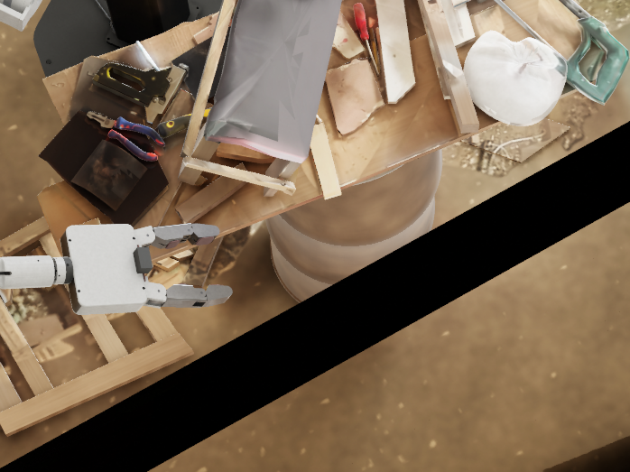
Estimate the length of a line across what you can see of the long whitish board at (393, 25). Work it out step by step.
Real size ≈ 5.5 cm
Endpoints: (379, 28), (406, 24)
Size in the image = √((406 - 379)² + (28 - 24)²) = 27 px
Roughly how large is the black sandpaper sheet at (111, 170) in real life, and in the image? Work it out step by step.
Real size ≈ 10.4 cm
Endpoints: (94, 194), (126, 151)
Size in the image = √((126 - 94)² + (194 - 151)²) = 54 px
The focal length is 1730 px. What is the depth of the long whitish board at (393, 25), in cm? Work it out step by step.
Depth = focal length × real size / size in the image = 1730 × 5.5 / 27 = 352.4 cm
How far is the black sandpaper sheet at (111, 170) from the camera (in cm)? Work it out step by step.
Depth = focal length × real size / size in the image = 1730 × 10.4 / 54 = 333.2 cm
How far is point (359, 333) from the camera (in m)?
1.413
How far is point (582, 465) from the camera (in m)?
4.071
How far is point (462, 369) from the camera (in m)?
4.154
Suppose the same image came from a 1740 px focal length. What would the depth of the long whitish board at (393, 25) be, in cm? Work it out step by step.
Depth = focal length × real size / size in the image = 1740 × 5.5 / 27 = 354.4 cm
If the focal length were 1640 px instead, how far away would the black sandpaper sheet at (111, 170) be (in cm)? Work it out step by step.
Depth = focal length × real size / size in the image = 1640 × 10.4 / 54 = 315.9 cm
